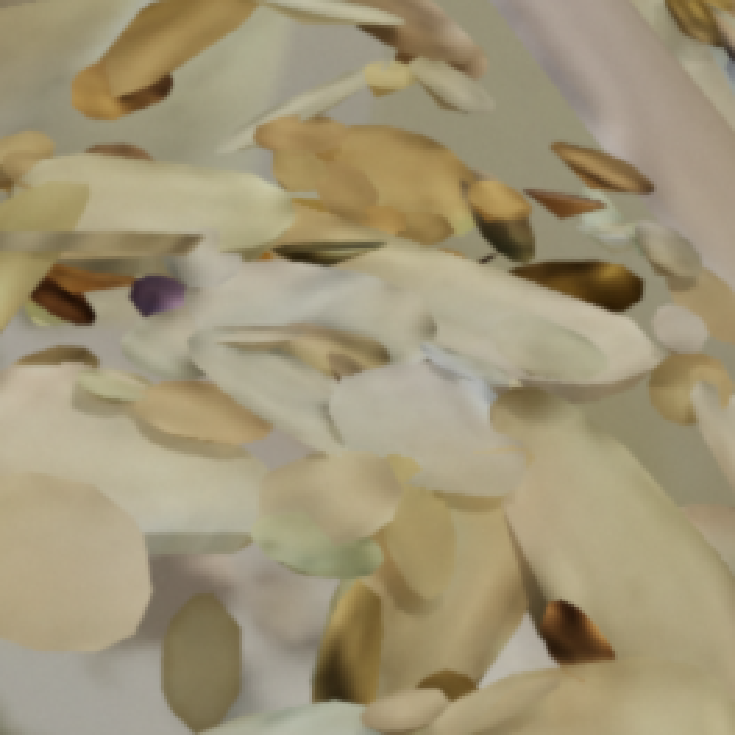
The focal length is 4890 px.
Could you estimate how far the spot at (6, 416) is from the camera?
0.37 m
Tell me the depth offset from the spot at (329, 496) to the spot at (285, 9).
0.07 m
Give the depth of the spot at (625, 605) relative to the camera.
0.37 m
